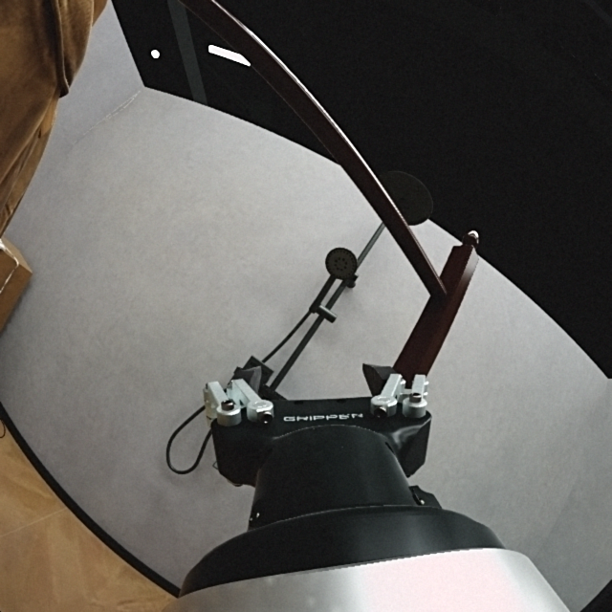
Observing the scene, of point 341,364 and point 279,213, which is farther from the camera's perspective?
point 279,213

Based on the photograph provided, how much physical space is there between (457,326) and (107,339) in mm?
1558

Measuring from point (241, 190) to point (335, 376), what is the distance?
3.107 ft

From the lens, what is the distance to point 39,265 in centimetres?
118.4

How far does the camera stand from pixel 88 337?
1112 millimetres

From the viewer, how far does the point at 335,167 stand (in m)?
1.403

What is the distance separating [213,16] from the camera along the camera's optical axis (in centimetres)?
18.2

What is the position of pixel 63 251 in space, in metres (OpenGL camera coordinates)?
(-1.292, 0.288, -1.211)

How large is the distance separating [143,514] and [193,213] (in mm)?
1384

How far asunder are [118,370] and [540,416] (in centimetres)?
201.8

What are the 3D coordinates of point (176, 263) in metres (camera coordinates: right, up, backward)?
(-0.570, 0.187, -1.224)

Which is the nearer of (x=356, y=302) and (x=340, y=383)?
(x=340, y=383)

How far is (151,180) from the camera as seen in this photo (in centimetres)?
133.9

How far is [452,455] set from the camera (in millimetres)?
1068

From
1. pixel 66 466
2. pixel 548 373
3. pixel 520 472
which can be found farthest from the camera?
pixel 548 373

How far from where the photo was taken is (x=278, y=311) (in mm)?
1194

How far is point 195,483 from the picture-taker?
99.1 centimetres
